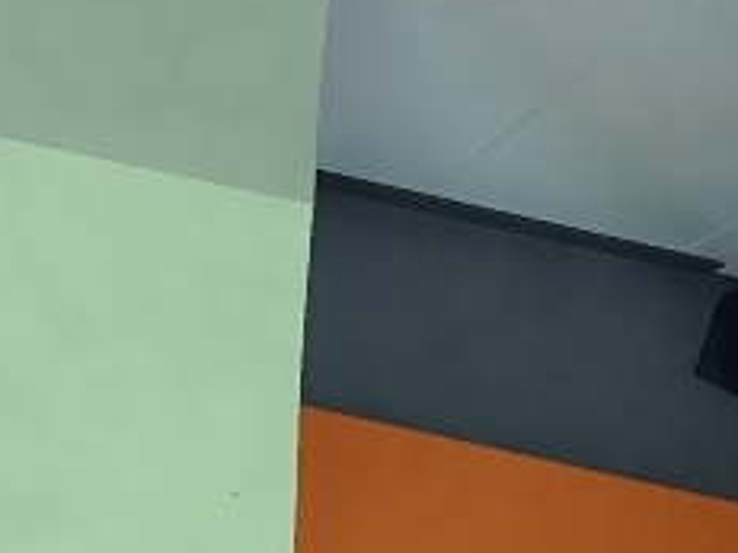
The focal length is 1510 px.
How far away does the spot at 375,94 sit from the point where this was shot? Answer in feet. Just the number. 6.1
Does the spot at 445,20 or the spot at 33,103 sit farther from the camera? spot at 445,20
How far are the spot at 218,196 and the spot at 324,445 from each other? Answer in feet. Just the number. 2.8
